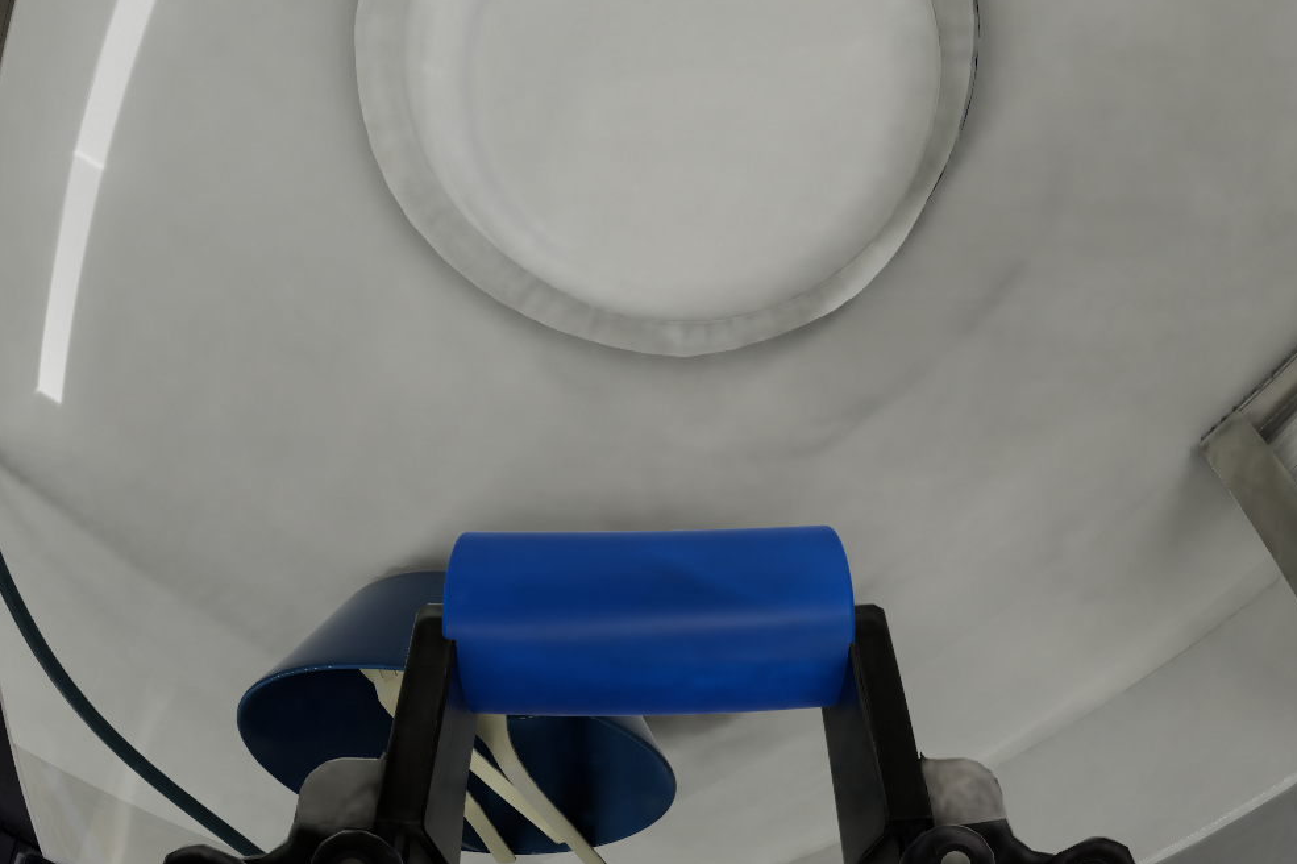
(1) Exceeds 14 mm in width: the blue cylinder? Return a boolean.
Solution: true
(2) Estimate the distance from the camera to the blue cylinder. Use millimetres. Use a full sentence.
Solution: Along the camera's viewing axis, the blue cylinder is 104 mm out.
